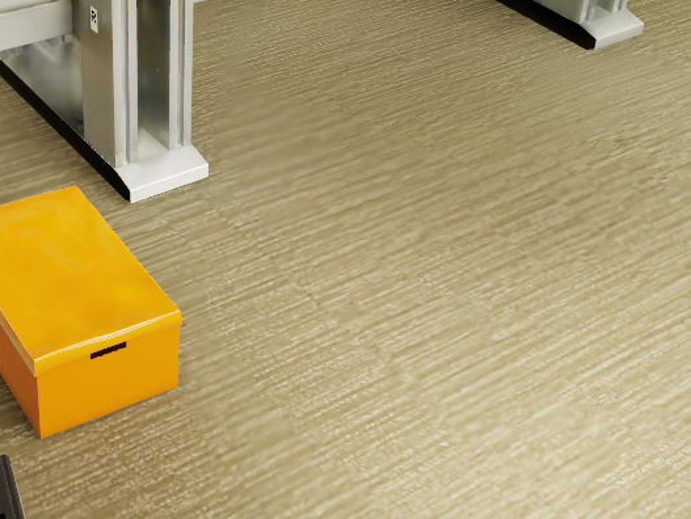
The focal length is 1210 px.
Give me the depth of the orange box lid at (x=54, y=309). (in metres) A rough figure will do. Tell me briefly.

Close to 1.9 meters.

What's the z-distance of pixel (x=451, y=241) from the camera? (in metres) A rough figure will do. Answer in a sentence.

Its depth is about 2.4 meters.

How far away does pixel (x=139, y=195) sit from the point where this was shot? (in metres) A rough figure will do. Tell me briefly.

Around 2.4 meters.

From where this photo was taken, how far away is pixel (x=178, y=181)? (in metres) A rough figure will do. Answer in a sentence.

Pixel (x=178, y=181) sits about 2.5 meters away.

Which of pixel (x=240, y=113) and pixel (x=627, y=376) is at the front, depth-wise? Answer in a sentence.

Pixel (x=627, y=376) is nearer.

Could you check if pixel (x=213, y=157) is closer to the camera than 2 meters? (Y/N)

N

